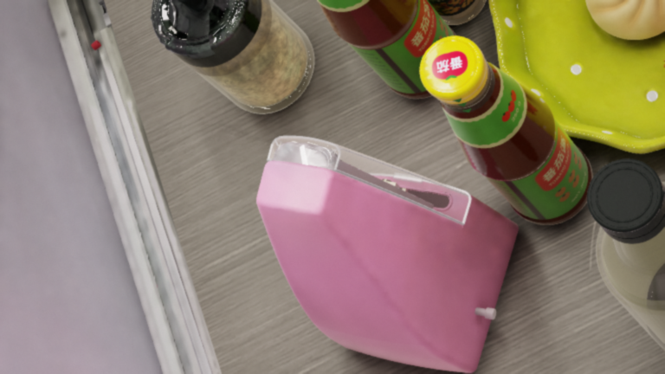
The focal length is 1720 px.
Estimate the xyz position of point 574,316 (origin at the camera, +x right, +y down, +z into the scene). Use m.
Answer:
(0.138, 0.074, 0.977)

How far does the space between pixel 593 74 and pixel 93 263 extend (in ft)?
1.115

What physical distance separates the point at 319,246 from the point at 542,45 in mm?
243

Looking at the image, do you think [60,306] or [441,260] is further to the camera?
[60,306]

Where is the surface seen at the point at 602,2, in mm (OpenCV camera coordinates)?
(155, -107, 990)

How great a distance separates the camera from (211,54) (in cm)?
100.2

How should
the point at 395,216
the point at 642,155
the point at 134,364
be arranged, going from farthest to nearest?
the point at 134,364 → the point at 642,155 → the point at 395,216

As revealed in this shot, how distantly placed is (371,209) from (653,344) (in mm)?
198

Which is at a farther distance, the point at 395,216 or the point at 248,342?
the point at 248,342

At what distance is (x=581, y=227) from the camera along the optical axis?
39.06 inches

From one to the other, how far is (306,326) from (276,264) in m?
0.046

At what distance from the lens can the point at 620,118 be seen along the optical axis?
0.994 metres

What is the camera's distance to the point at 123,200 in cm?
116.4

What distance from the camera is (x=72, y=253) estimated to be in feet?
3.530

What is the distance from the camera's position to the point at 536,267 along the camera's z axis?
995 millimetres

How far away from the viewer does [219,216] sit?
3.559 feet

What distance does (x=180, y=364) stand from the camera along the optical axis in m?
1.109
